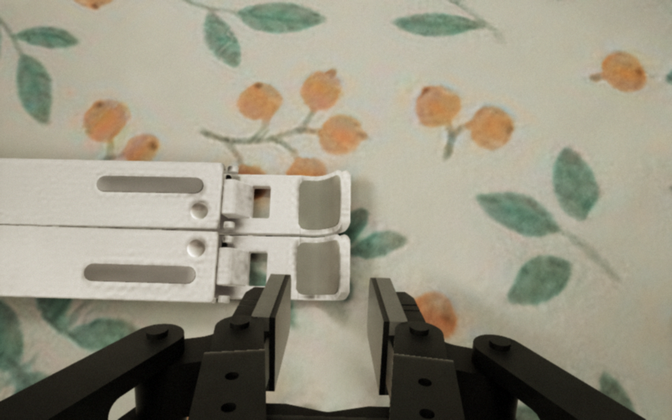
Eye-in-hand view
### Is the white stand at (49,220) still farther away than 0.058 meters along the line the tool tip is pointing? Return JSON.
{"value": false}

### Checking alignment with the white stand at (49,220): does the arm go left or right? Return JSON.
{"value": "left"}

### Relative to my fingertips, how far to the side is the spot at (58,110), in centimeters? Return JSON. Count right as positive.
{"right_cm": -13.6}

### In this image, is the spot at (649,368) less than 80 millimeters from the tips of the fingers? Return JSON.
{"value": false}

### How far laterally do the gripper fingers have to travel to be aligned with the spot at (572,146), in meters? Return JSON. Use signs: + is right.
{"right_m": 0.121}

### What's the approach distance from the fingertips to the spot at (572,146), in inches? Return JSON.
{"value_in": 3.2}

